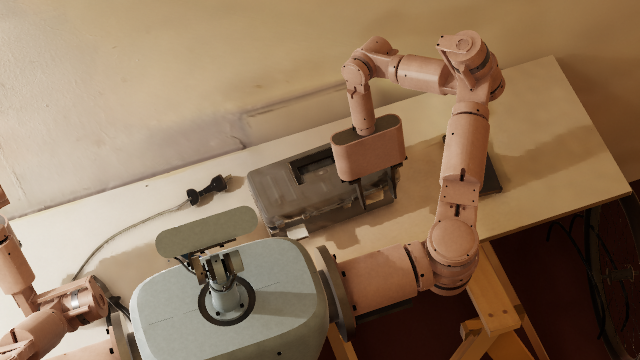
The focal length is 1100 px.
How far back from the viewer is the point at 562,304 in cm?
320.0

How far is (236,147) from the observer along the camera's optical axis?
258.6 centimetres

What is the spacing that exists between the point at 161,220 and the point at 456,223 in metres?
0.90

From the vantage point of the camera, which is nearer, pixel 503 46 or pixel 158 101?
pixel 158 101

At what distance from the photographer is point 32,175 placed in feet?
7.96

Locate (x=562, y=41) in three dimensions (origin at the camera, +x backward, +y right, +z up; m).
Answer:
(-2.679, 0.589, 0.336)

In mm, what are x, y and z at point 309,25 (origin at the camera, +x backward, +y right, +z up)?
(-2336, -22, 327)

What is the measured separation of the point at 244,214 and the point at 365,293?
0.29 m

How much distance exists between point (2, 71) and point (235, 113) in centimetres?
54.8

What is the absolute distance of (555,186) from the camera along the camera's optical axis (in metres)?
2.49

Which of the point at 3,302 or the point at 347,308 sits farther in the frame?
the point at 3,302

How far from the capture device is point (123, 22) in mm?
2153

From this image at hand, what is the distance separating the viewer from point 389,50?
218.4cm

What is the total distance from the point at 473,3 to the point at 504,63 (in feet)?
0.87

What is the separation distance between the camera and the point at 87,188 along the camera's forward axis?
252.4 cm

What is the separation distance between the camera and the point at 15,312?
7.831 ft
